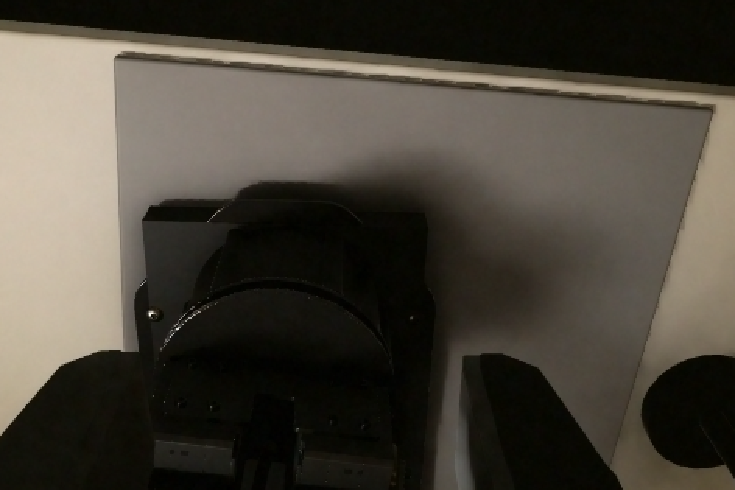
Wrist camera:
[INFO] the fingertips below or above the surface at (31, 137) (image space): below
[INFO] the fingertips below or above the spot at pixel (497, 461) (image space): above
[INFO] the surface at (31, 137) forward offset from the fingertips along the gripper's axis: 0.25 m
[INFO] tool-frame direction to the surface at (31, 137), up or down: down
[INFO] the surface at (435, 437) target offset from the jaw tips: right by 0.05 m, down by 0.23 m and forward by 0.23 m
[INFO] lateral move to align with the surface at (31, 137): left by 0.15 m
